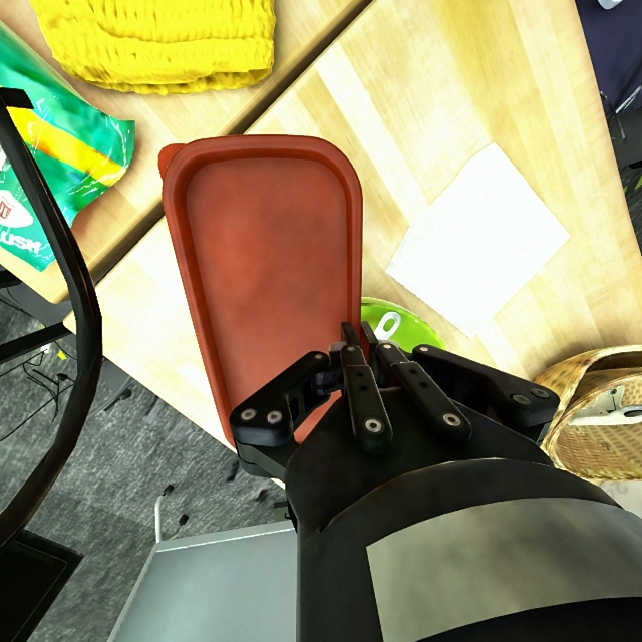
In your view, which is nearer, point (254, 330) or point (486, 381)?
point (486, 381)

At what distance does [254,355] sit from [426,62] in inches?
11.83

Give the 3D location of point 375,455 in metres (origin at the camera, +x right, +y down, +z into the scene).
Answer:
(0.017, 0.042, 0.073)

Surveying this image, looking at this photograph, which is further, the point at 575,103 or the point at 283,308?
the point at 575,103

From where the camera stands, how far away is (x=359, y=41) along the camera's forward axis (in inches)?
8.08

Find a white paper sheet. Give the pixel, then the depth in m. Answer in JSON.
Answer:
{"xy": [435, 257], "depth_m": 0.272}

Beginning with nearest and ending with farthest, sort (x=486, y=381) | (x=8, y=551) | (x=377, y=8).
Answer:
(x=486, y=381)
(x=377, y=8)
(x=8, y=551)

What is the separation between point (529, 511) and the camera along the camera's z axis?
3.4 centimetres

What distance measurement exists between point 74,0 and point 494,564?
359 mm

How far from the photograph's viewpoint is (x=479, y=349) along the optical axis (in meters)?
0.322

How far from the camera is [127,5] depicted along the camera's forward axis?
0.578ft

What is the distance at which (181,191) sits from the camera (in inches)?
5.23

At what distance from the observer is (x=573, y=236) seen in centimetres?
27.4

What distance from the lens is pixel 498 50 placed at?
8.34 inches

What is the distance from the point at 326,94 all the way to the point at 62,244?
0.244m

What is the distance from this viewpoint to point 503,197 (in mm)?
253

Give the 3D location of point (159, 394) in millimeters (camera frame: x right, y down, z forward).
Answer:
(-221, 101, 324)

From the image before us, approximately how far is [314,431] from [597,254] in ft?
1.336
